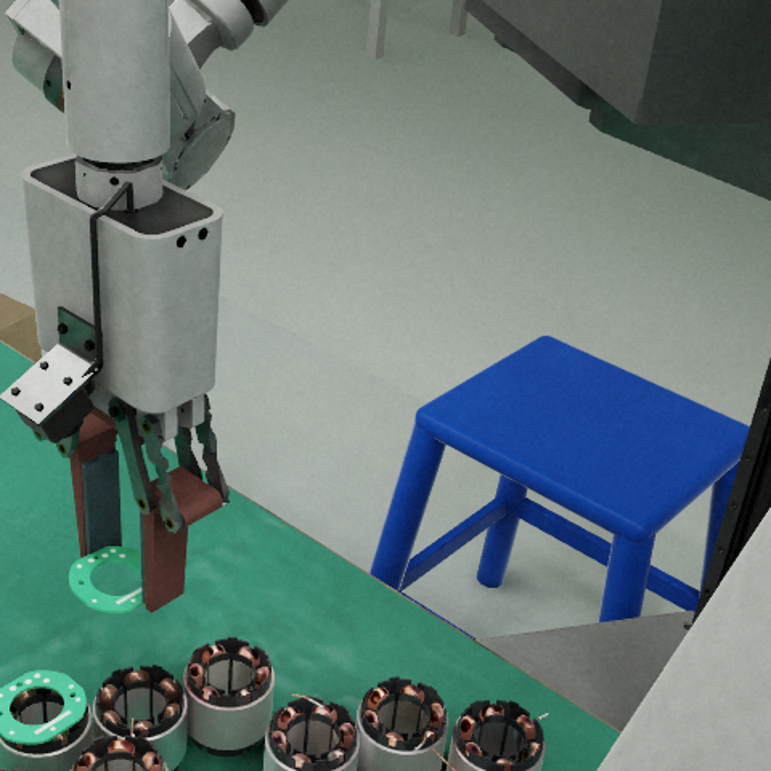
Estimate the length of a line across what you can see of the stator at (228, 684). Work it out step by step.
True size ≈ 5.8 cm
Opposite edges: (228, 636), (228, 756)
Size in pixels = 756 - 636 = 120 px
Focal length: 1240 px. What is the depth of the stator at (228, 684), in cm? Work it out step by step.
Depth = focal length · true size / size in pixels = 1240 · 5.8 / 120 = 59.9 cm
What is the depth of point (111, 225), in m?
0.47
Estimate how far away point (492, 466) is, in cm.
138.1
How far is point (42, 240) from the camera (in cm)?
51.1
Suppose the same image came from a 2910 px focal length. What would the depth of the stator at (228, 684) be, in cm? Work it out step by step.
Depth = focal length · true size / size in pixels = 2910 · 5.8 / 120 = 140.7 cm
